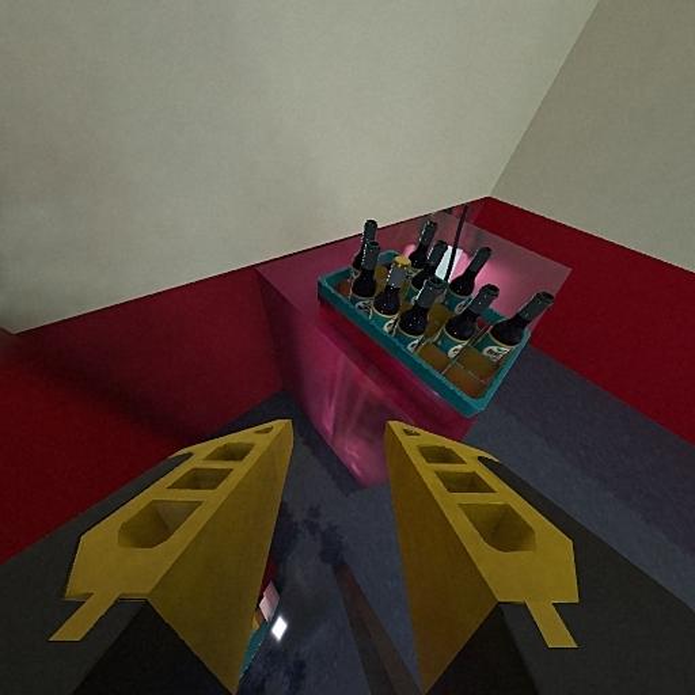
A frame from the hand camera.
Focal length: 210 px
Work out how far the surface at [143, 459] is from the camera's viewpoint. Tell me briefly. About 427 millimetres from the camera.
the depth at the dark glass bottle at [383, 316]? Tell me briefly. Roughly 382 millimetres from the viewpoint.
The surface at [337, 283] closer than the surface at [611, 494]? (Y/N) Y
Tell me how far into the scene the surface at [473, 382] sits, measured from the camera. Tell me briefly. Roughly 371 millimetres from the viewpoint.
